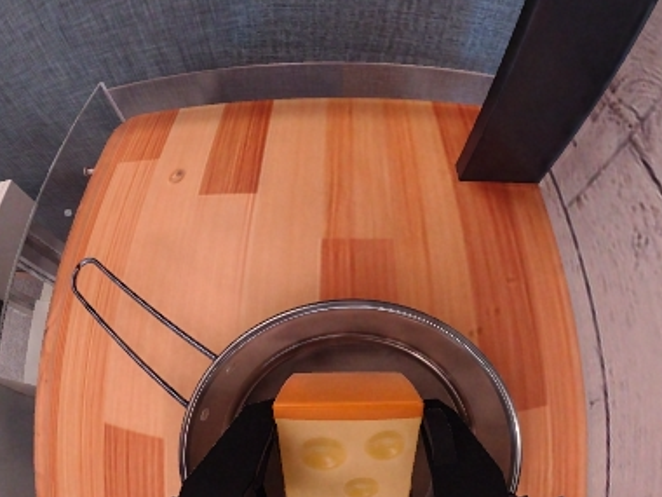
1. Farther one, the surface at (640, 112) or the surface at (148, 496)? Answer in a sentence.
Between the surface at (640, 112) and the surface at (148, 496), the object deeper in the scene is the surface at (148, 496).
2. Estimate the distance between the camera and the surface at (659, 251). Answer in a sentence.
From where the picture was taken, the surface at (659, 251) is about 2.7 in away.
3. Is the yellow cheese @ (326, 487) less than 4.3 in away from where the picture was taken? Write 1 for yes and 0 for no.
1
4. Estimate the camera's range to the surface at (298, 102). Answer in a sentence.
The camera sees the surface at (298, 102) at a depth of 6.9 in.
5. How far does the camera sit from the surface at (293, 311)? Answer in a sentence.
The surface at (293, 311) has a depth from the camera of 3.7 in.
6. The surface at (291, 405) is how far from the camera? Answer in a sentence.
Relative to the camera, the surface at (291, 405) sits at a depth of 3.0 in.
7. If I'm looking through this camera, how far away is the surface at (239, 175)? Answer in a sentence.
In camera coordinates, the surface at (239, 175) has a depth of 6.0 in.
